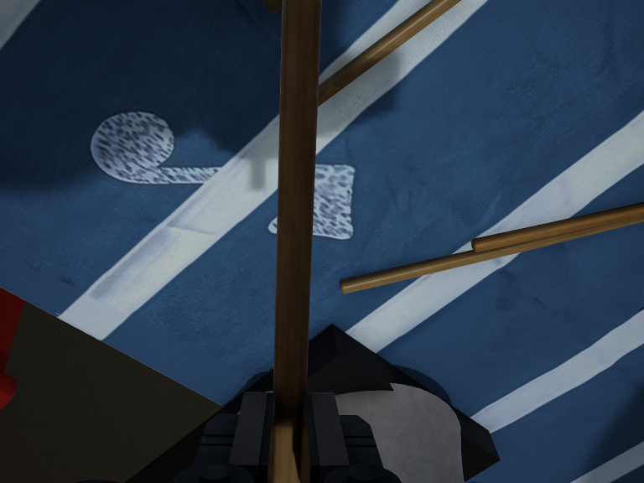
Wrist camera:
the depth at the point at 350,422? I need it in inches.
6 inches
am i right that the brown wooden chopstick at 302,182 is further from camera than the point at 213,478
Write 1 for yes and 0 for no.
1
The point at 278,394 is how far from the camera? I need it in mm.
148 millimeters
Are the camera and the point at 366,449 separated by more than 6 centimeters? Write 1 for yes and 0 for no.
1
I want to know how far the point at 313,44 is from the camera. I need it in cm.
12 centimeters
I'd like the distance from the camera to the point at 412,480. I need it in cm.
39 centimeters
